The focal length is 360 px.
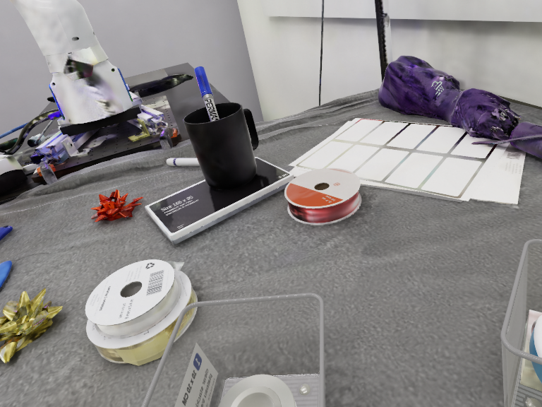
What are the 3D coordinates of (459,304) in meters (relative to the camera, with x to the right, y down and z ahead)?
(0.161, 0.086, 0.299)

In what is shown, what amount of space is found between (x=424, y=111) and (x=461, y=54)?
0.185m

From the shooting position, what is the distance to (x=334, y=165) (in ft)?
1.825

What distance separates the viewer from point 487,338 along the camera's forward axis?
268 mm

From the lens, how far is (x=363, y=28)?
1.016 metres

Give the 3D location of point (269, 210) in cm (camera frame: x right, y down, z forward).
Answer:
(-0.2, 0.9, 49.4)

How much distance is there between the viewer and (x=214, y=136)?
0.479 metres

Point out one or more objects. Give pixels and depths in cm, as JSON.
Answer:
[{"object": "white ribbon spool", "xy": [152, 291], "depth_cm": 34.1}, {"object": "flat black rectangular box", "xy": [169, 214], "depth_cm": 50.5}, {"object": "white label sheets", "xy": [368, 141], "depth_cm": 60.5}, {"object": "black cup", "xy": [228, 152], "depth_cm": 49.4}]

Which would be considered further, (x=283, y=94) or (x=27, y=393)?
(x=283, y=94)

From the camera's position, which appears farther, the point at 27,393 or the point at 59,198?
the point at 59,198

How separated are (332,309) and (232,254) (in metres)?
0.148

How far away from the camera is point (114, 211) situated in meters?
0.545

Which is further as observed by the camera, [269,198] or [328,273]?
[269,198]

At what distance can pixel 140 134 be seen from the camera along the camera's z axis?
0.841 m

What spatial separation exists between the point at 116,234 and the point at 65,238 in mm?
85

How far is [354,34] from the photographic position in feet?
3.506

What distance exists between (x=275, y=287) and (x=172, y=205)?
0.230 metres

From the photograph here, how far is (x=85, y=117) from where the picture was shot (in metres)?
0.813
